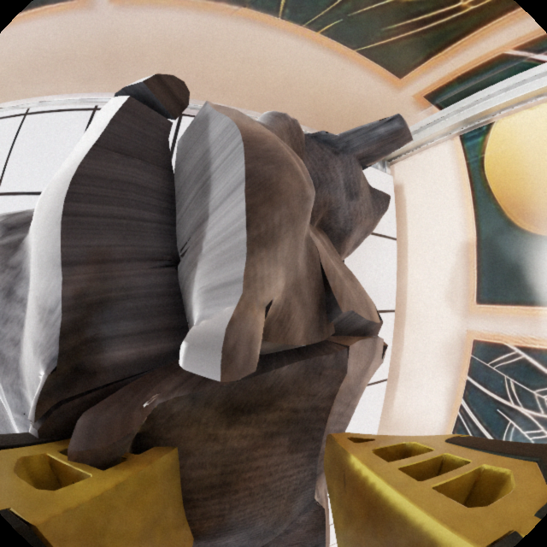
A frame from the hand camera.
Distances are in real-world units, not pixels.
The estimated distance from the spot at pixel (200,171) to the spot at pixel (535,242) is 12.0 inches.
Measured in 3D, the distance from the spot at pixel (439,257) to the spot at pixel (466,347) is 4.8 inches.
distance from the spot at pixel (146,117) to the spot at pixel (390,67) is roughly 11.2 inches
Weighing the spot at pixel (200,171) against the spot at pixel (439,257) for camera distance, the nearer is the spot at pixel (200,171).
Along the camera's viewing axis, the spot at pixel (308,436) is 2.6 inches out.
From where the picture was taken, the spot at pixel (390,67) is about 7.5 inches away.
